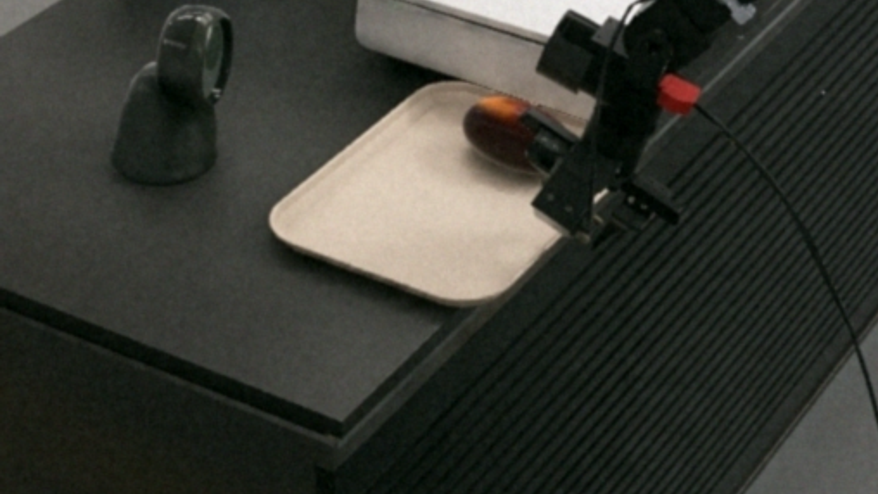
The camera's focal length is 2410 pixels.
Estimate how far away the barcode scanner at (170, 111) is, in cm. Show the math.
Real size ~ 17.3 cm
Endpoints: (159, 186), (186, 5)
Apparent size = sqrt((186 - 159)**2 + (186 - 5)**2) = 183 px
Distance from the camera = focal length * real size / apparent size = 2410 * 17.3 / 183 = 227.8 cm
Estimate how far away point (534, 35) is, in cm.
235.5
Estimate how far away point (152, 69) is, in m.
2.289
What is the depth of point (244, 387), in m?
2.039
